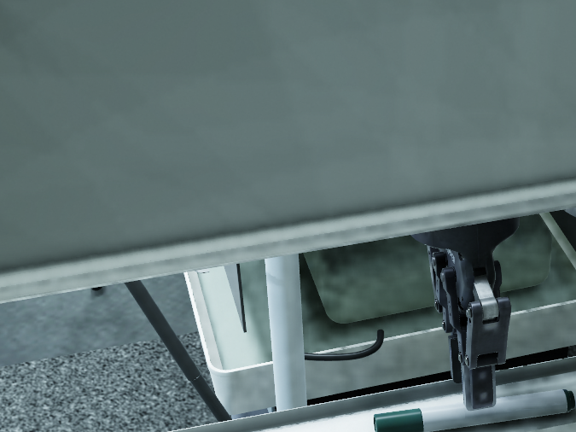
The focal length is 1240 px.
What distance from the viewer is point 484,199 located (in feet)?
2.34

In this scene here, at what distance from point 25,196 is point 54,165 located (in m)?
0.03

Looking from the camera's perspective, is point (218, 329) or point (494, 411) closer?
point (494, 411)

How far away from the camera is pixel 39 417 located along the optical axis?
6.113ft

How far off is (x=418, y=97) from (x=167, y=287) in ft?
4.79

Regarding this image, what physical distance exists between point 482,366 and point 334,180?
202 mm

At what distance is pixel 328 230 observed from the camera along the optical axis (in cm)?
70.4

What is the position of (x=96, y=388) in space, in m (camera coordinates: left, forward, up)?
(0.293, 1.905, -0.262)

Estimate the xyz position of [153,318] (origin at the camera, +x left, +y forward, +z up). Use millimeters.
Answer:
(156, 1444, -119)

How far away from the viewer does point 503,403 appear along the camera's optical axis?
0.88 m

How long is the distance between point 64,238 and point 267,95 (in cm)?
13.8

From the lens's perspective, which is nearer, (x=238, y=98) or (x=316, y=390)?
(x=238, y=98)

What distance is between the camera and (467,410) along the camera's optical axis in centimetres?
87.6

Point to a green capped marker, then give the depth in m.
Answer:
(450, 412), 0.875 m

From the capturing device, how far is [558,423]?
88.2 centimetres

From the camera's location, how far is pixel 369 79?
2.146 feet

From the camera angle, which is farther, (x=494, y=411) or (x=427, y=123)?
(x=494, y=411)

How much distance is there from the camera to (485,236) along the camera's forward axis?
795 millimetres
